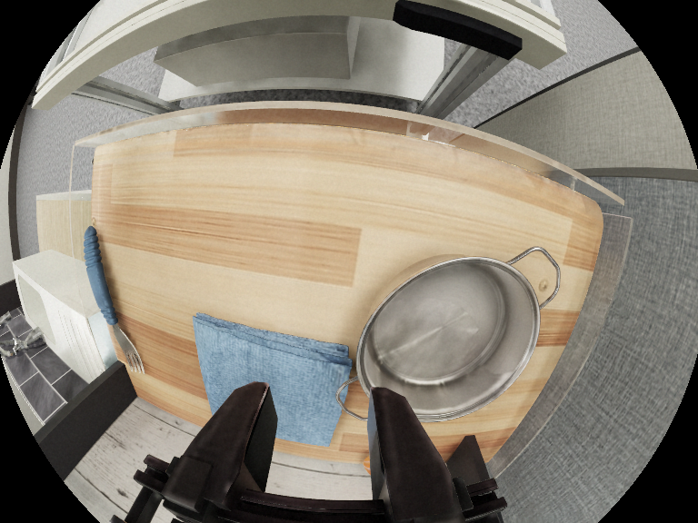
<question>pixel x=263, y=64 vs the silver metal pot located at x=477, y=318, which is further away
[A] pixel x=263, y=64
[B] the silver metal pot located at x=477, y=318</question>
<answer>[A] pixel x=263, y=64</answer>
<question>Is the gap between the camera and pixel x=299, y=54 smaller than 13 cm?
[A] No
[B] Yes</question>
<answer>[A] No</answer>
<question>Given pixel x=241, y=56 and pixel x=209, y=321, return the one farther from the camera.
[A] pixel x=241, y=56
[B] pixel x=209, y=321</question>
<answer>[A] pixel x=241, y=56</answer>
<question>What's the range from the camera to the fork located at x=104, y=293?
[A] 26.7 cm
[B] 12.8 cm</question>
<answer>[B] 12.8 cm</answer>
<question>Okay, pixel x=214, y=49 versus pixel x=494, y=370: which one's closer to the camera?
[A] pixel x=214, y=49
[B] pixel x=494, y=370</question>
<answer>[B] pixel x=494, y=370</answer>
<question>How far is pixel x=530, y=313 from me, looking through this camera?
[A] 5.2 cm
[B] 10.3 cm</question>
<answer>[B] 10.3 cm</answer>
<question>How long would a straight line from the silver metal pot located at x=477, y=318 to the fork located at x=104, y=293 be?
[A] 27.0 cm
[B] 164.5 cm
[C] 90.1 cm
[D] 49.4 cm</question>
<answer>[A] 27.0 cm</answer>
